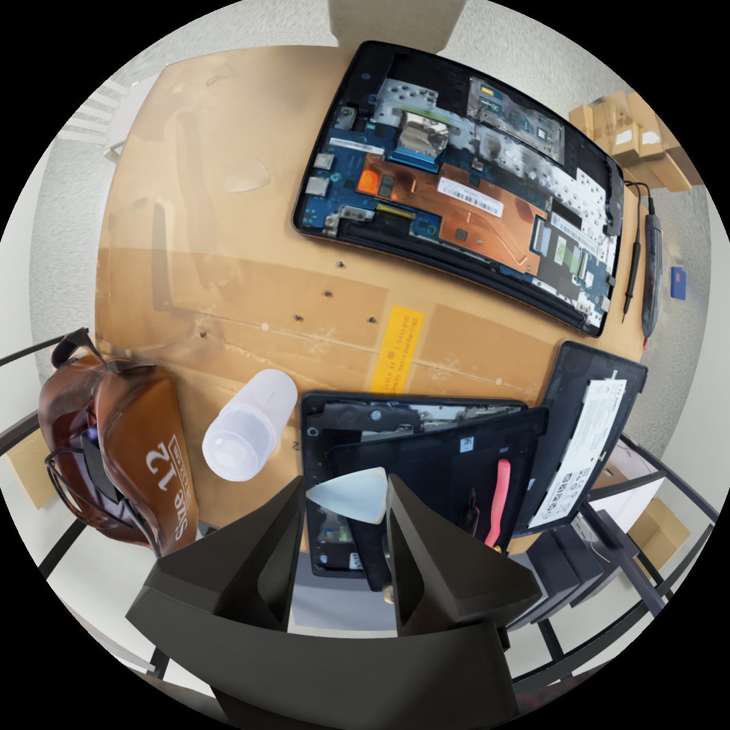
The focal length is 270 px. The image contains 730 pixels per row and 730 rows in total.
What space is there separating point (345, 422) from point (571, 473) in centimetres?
29.8

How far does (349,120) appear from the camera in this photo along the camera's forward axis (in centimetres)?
13.3

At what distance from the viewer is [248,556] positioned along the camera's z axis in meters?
0.04

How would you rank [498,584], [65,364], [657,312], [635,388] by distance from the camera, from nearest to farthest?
[498,584] → [65,364] → [657,312] → [635,388]

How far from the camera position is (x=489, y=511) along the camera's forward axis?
0.24 metres

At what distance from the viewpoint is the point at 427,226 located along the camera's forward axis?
0.16m

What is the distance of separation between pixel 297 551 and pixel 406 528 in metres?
0.05

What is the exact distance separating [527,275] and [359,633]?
75.10 inches

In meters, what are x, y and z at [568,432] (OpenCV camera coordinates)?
(0.231, 0.077, 0.233)

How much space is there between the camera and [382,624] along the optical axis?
42.1 centimetres

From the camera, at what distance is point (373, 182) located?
0.15 metres

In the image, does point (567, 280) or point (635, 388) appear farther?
point (635, 388)

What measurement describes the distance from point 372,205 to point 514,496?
31.2cm

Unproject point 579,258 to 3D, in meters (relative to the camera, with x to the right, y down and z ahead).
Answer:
(0.189, -0.094, 0.167)

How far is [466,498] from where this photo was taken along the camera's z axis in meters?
0.23

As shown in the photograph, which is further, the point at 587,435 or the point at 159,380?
the point at 587,435

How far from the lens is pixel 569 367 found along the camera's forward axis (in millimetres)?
209
